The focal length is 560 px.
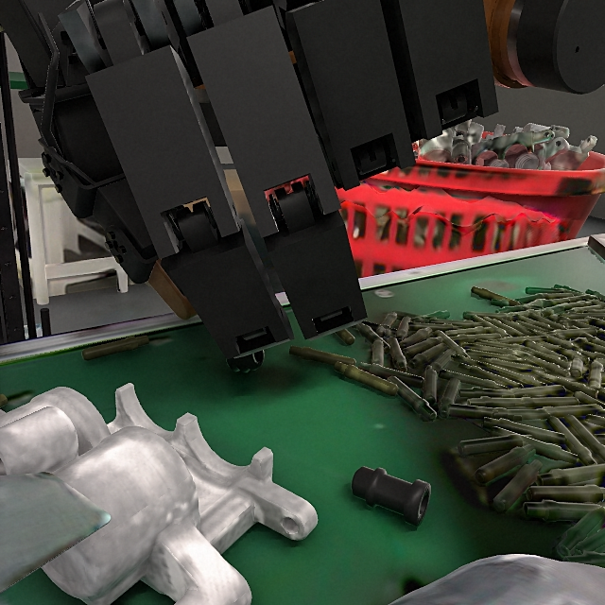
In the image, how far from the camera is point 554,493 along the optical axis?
0.627ft

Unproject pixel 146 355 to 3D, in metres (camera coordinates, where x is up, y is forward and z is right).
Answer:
(-0.026, 0.267, -0.075)

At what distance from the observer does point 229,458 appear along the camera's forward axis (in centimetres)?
20.2

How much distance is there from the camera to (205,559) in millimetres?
136

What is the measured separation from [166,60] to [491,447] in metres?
0.176

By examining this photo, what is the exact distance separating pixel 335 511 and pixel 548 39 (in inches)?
15.49

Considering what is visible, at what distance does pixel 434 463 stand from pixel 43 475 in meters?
0.138

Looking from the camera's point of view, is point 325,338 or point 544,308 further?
point 544,308

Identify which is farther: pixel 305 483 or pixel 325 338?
pixel 325 338

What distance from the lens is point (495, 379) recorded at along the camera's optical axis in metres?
0.265

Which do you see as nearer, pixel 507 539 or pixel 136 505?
pixel 136 505

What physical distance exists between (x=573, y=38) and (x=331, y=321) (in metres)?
0.348

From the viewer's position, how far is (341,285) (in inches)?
7.50

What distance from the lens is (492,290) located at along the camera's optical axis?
398mm

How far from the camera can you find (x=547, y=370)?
277 millimetres

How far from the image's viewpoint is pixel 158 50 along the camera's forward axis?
0.496ft

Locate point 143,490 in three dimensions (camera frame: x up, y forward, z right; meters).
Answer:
(-0.044, 0.132, -0.038)
